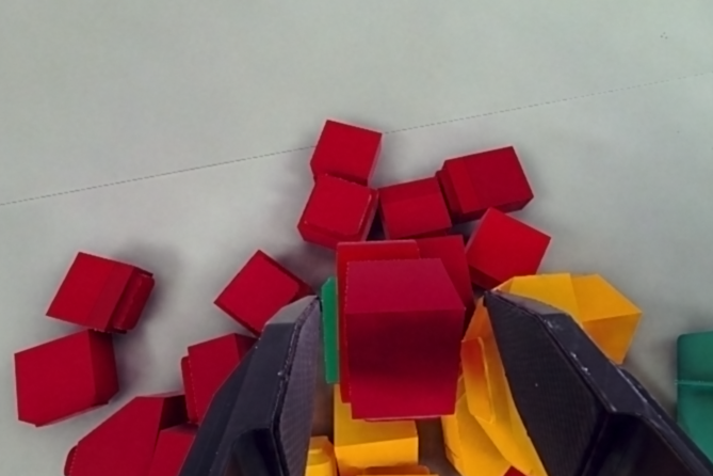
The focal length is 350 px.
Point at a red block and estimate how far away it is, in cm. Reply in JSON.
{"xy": [58, 374], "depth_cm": 15.2}
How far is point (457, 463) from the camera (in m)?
0.137
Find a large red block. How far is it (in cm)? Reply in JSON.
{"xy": [388, 312], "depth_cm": 9.2}
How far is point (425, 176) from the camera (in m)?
0.201
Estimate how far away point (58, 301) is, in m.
0.161
